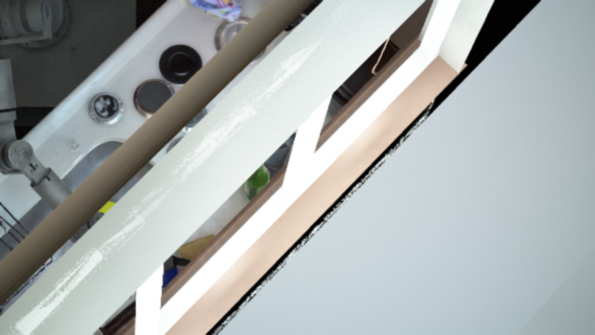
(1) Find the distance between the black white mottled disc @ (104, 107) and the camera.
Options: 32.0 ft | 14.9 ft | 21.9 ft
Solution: 14.9 ft
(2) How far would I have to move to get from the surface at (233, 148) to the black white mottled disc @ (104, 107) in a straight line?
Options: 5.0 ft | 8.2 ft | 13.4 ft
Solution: 5.0 ft
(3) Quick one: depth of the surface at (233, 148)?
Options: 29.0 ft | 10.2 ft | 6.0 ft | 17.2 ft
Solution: 10.2 ft
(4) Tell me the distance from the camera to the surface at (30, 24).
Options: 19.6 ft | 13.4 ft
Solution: 13.4 ft
